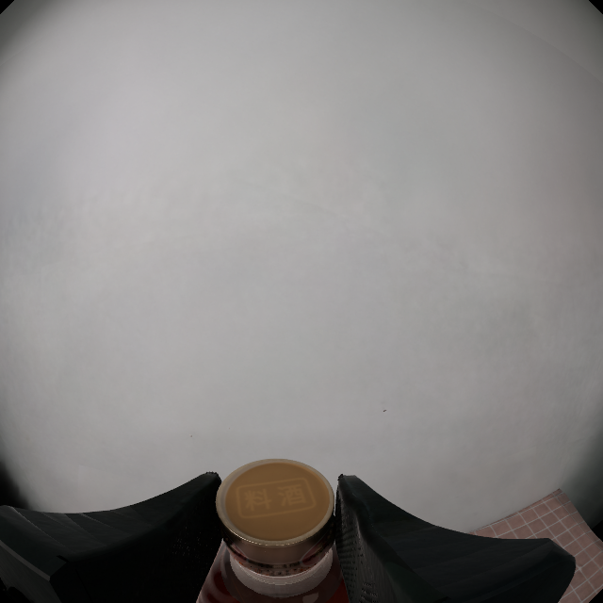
The spot at [497, 105] is at a depth of 29.3 centimeters.
In camera coordinates, the spot at [138, 358] has a depth of 32.7 centimeters.
The camera sees the spot at [313, 387] at a depth of 34.3 centimeters.
In camera coordinates, the spot at [421, 111] has a depth of 29.4 centimeters.
The camera is separated from the spot at [224, 62] by 27.3 centimeters.
